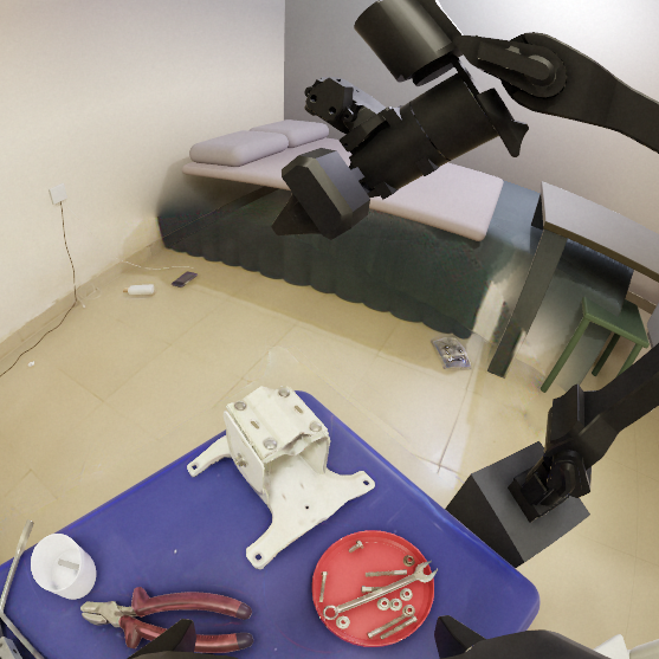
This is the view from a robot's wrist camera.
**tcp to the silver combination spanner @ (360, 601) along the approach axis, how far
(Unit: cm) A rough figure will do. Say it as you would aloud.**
twenty-two centimetres

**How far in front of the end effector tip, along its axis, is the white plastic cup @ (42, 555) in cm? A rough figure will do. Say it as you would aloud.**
twenty-one centimetres

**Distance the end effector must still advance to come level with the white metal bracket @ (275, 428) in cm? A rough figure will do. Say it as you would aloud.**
twenty-six centimetres

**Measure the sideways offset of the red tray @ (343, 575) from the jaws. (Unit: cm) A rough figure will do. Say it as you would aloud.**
right four centimetres

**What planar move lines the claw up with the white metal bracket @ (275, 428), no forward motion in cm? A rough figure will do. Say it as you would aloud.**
left three centimetres and up two centimetres

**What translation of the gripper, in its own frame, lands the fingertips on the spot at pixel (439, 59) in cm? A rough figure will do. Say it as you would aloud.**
right nine centimetres, up thirty centimetres and forward ten centimetres

